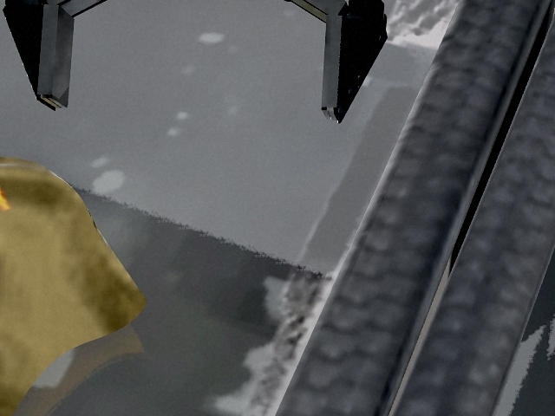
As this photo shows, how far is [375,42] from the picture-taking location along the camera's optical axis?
630 mm

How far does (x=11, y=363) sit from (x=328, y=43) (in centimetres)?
22.8

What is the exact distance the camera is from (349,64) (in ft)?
2.067

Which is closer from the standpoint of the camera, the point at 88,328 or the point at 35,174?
the point at 88,328

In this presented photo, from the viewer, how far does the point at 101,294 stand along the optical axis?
77.7 cm

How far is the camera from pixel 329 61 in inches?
24.82

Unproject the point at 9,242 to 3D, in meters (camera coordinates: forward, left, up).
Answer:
(0.803, 0.132, -0.017)

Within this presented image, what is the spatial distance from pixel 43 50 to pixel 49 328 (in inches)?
6.72

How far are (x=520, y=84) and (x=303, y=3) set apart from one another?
1.405 ft

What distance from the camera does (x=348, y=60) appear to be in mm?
630

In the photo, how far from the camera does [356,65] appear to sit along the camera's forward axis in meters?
0.630

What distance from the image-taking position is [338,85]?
2.066 feet

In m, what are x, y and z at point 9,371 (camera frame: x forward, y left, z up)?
(0.742, 0.122, -0.075)

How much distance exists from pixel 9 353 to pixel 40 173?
4.54 inches

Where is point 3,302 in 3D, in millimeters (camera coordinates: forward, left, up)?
(778, 131, -45)

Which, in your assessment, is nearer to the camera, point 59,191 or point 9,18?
point 9,18

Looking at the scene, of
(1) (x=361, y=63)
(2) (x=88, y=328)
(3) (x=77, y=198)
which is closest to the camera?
(1) (x=361, y=63)

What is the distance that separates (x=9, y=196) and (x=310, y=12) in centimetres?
23.7

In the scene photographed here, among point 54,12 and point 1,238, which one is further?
point 1,238

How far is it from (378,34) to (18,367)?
0.791 ft

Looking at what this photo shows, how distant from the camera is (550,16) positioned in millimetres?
1029

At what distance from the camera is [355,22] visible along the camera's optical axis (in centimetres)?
63.1

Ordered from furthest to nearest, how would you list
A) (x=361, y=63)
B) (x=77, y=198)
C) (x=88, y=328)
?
(x=77, y=198), (x=88, y=328), (x=361, y=63)
